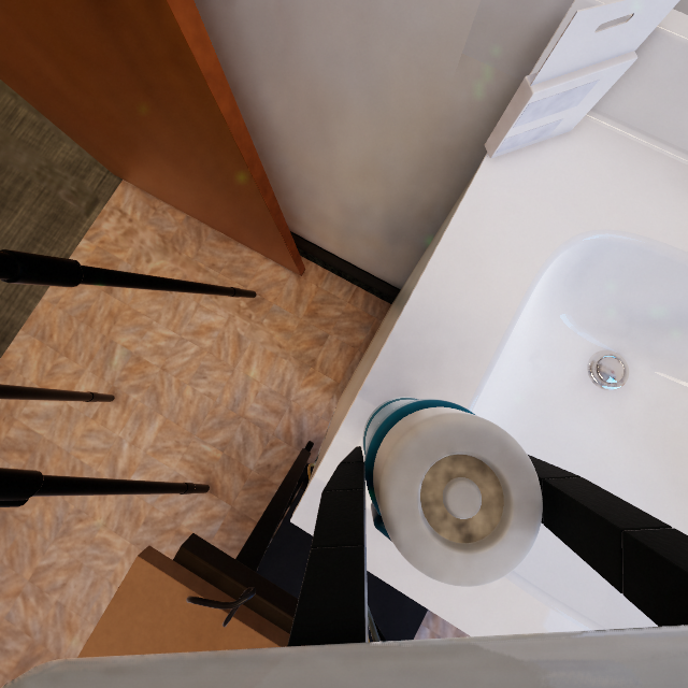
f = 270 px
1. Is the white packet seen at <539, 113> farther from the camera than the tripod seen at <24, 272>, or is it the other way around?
The tripod
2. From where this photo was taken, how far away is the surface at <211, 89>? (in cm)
37.6 cm
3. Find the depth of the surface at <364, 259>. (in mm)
881 mm
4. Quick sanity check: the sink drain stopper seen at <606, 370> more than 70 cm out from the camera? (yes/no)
No
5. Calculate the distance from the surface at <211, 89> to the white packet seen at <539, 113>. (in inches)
16.6 in
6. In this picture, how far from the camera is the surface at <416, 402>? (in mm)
123 mm
